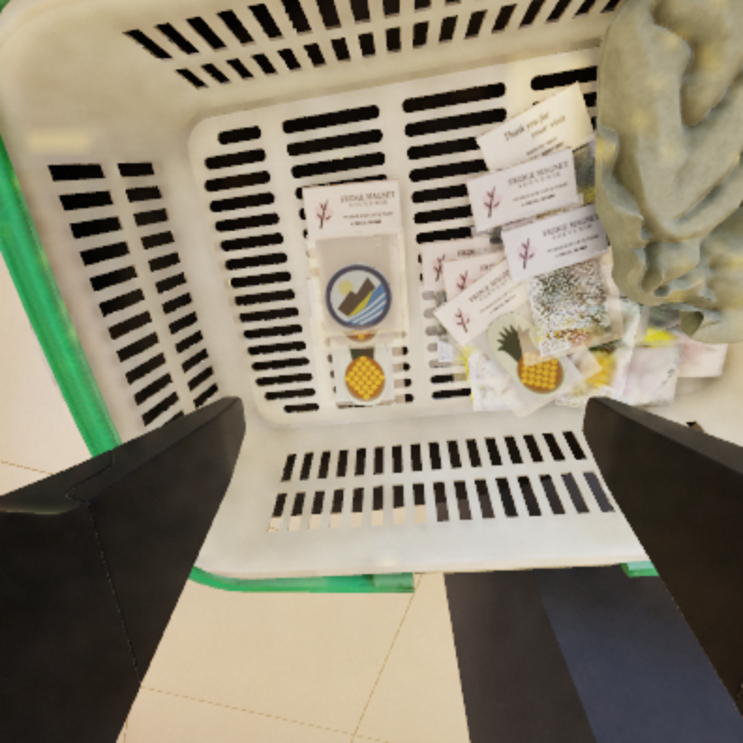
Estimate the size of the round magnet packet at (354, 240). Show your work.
Actual size ≈ 9.7 cm
Endpoints: (350, 184), (363, 333)
Size in the image = √((363 − 350)² + (333 − 184)²) = 150 px
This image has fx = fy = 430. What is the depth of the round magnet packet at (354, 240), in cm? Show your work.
Depth = focal length × actual size / size in the image = 430 × 9.7 / 150 = 27.8 cm
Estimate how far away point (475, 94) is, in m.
0.270
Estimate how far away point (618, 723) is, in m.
0.222
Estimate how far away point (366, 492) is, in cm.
27.6
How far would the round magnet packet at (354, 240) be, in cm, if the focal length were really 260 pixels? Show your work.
Depth = focal length × actual size / size in the image = 260 × 9.7 / 150 = 16.8 cm
